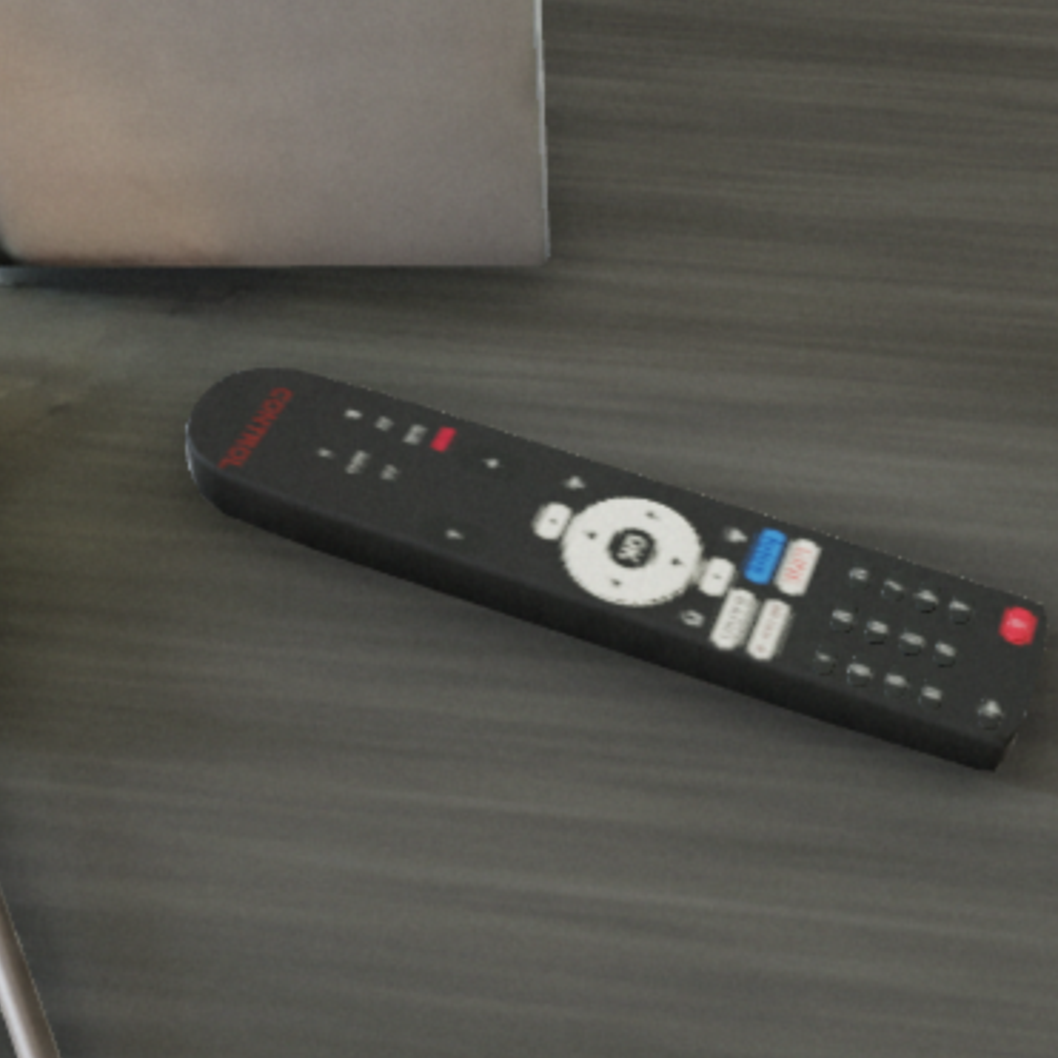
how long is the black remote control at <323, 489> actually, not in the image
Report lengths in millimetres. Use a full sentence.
Along its longest axis, the black remote control at <323, 489> measures 176 millimetres.
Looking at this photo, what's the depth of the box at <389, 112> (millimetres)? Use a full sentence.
In camera coordinates, the box at <389, 112> has a depth of 391 millimetres.
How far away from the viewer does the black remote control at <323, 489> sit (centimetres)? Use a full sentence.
The distance between the lens and the black remote control at <323, 489> is 36.3 centimetres.
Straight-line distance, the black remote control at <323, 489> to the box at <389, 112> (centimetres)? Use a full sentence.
distance from the black remote control at <323, 489> to the box at <389, 112> is roughly 8.7 centimetres
